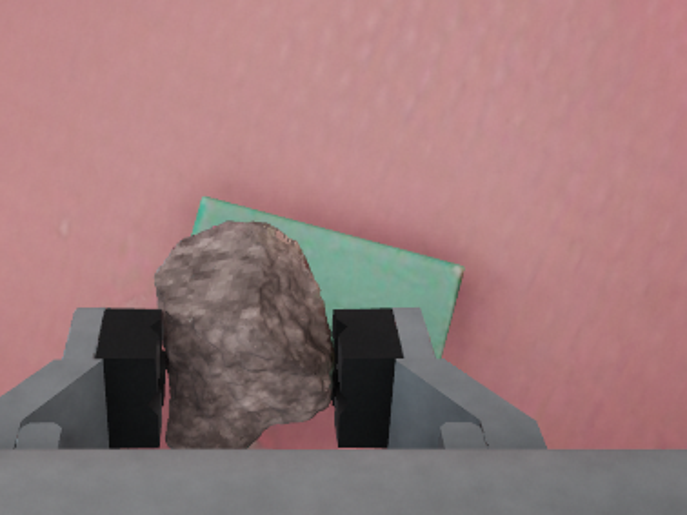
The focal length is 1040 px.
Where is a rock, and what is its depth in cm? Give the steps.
Location: (231, 343)
Edge pixels: (237, 222), (253, 441)
Size in pixels = √((253 − 237)² + (441 − 222)²) = 220 px
Real size ≈ 3.8 cm
Distance = focal length × real size ÷ size in pixels = 1040 × 3.8 ÷ 220 = 18.0 cm
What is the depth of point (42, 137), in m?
0.258
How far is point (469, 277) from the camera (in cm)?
24.7
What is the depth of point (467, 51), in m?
0.252
